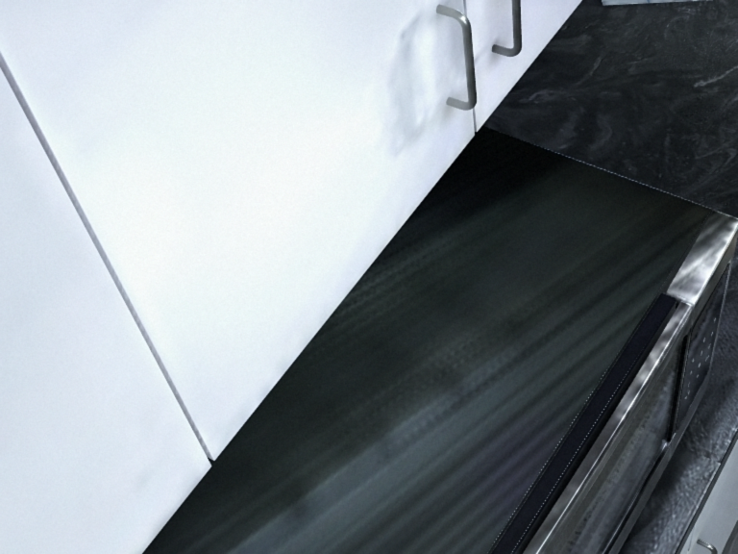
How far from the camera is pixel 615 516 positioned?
1.087 m

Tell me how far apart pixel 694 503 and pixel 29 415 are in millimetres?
865

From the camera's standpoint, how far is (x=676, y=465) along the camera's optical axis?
49.65 inches

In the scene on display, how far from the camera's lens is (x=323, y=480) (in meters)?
0.929

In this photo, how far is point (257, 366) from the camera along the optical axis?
82.7cm

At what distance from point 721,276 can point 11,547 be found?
2.412 ft

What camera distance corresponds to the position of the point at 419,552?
874mm

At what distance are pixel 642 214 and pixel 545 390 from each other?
234 millimetres

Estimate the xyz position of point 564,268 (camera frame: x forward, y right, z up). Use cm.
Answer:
(103.8, 19.6, 0.8)

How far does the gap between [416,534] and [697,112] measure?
1.005 m

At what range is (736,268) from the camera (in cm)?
143.1

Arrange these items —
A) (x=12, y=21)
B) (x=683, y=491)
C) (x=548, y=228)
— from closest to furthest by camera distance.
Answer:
(x=12, y=21), (x=548, y=228), (x=683, y=491)

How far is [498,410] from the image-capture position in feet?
3.111

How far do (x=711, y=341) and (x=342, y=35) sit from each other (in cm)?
62.9

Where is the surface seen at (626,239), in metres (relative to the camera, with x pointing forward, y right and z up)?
(1.051, 0.260, 0.038)

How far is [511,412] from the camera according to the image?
94.5cm

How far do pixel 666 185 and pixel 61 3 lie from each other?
117.9 cm

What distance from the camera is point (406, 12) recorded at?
0.820 metres

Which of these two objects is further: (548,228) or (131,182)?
(548,228)

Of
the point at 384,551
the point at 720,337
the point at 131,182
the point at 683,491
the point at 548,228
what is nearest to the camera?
the point at 131,182

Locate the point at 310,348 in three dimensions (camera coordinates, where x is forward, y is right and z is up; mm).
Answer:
(1022, -57, -71)

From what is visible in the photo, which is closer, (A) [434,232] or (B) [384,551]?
(B) [384,551]

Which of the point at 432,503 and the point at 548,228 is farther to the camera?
the point at 548,228
